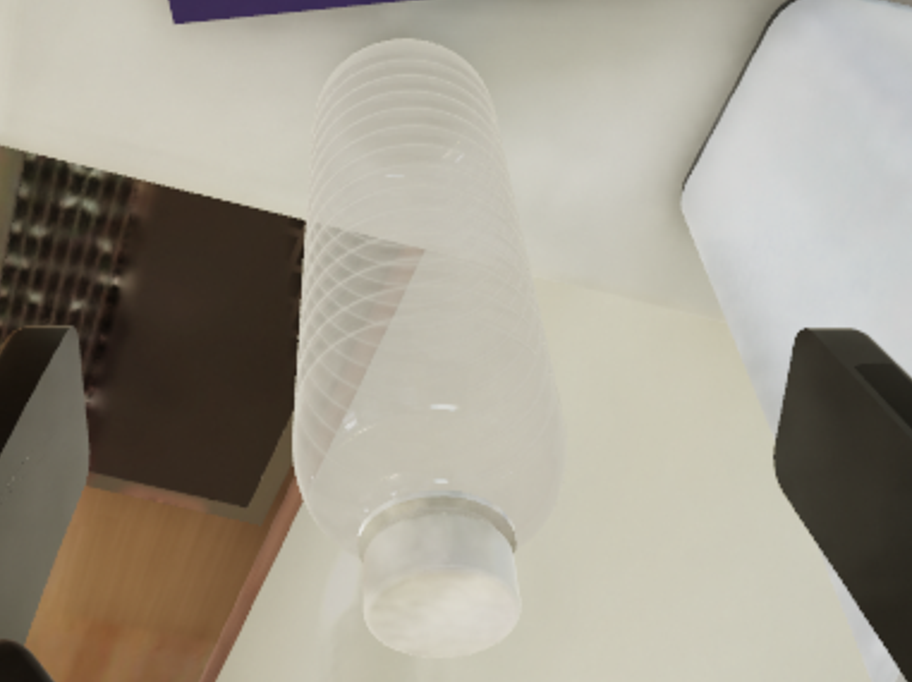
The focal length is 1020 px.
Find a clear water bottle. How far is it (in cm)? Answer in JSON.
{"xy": [398, 422], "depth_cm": 20.0}
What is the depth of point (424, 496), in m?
0.195
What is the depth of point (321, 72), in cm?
34.0
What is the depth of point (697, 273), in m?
0.390
